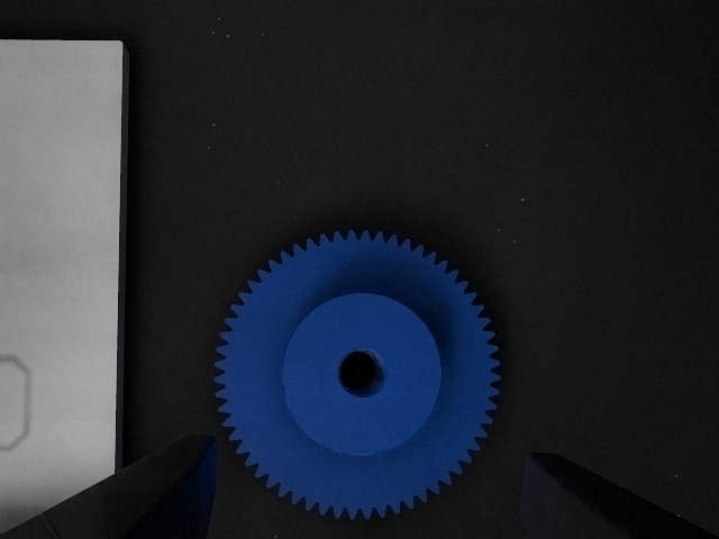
Tell me if the blue large disc at (x=305, y=301) is beyond 60 mm from the camera.
Yep.
Looking at this photo, what's the depth of point (x=233, y=404)? I need it in mm.
Estimated at 155 mm.
Please compute the straight-line distance between the blue large disc at (x=305, y=301) and point (x=507, y=156). I need it in mm.
They're about 62 mm apart.
What's the length of the vector from point (x=233, y=404) to point (x=520, y=136)? I need it in mm.
That's roughly 93 mm.
